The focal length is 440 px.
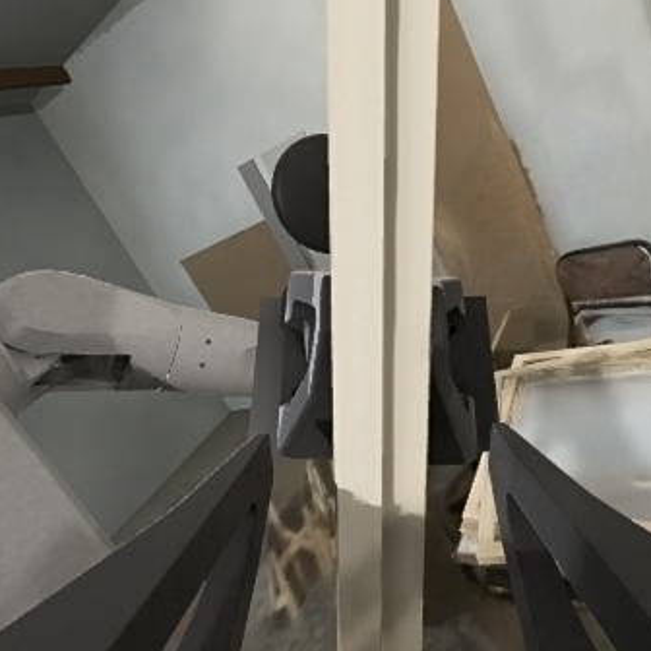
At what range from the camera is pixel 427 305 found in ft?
0.318

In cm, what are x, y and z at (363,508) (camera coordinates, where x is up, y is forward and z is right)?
(-3.8, 11.1, 1.2)

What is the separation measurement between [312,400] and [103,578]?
0.215 feet

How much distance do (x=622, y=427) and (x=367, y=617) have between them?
2.754 feet

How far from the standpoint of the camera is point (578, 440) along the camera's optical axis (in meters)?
0.795

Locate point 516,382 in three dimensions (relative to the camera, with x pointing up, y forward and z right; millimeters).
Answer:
(-98, 925, 432)

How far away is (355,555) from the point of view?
11.6 cm

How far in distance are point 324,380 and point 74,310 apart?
526 millimetres

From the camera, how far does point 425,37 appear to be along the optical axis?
7.6cm

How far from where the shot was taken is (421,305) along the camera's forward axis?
9.7 cm

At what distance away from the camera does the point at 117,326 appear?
57.8 centimetres

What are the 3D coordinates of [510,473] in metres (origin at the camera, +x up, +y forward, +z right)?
(-0.028, 0.092, 0.040)

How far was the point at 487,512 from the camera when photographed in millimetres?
701

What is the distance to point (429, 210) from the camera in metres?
0.089

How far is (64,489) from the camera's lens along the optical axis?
460 mm
